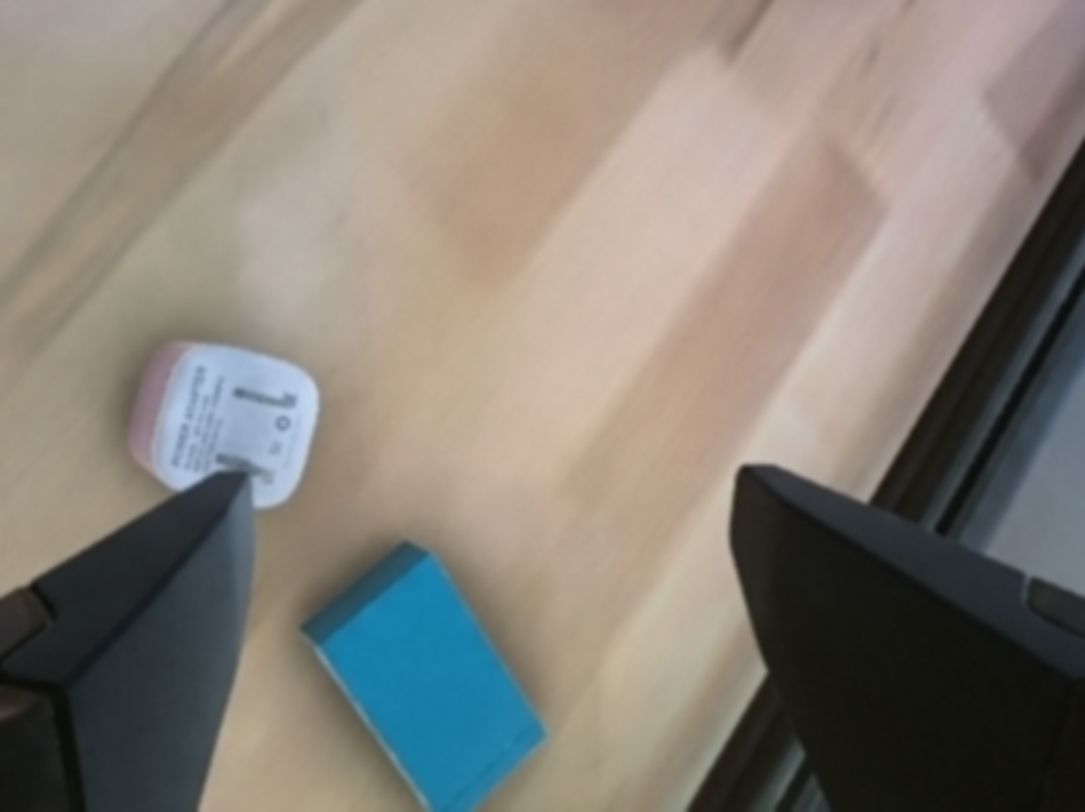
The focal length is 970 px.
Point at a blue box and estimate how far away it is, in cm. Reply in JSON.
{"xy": [430, 641], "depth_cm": 22.4}
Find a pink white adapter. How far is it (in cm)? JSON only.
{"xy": [223, 397], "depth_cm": 18.2}
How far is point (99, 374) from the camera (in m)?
0.206
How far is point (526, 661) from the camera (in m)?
0.253
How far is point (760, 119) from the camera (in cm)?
28.0
